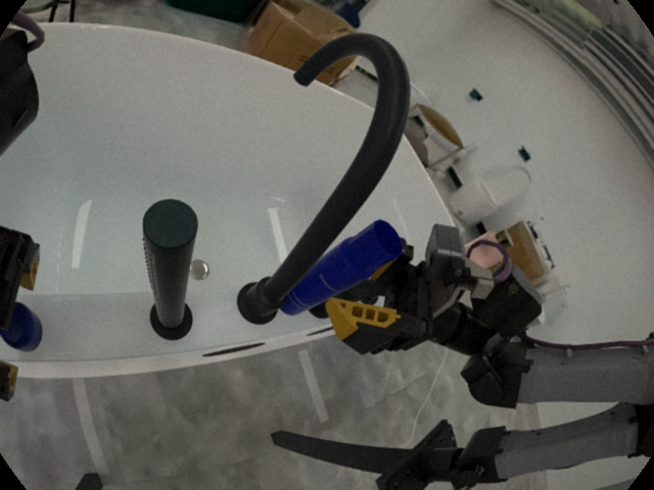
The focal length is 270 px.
How far into the scene is the black curved faucet spout at 343,207, counting from the camera, in mm? Number only.
193

Is point 299,225 nearer than 600 millimetres to the camera or not? Reply YES or NO.
NO.

If you measured straight from point 286,440 to the black curved faucet spout at 343,207 with a ruler, what would you get, in mm? Number only.
752

Work out how far point 286,440 is from the camera's viewpoint. Use mm. Number only.
630

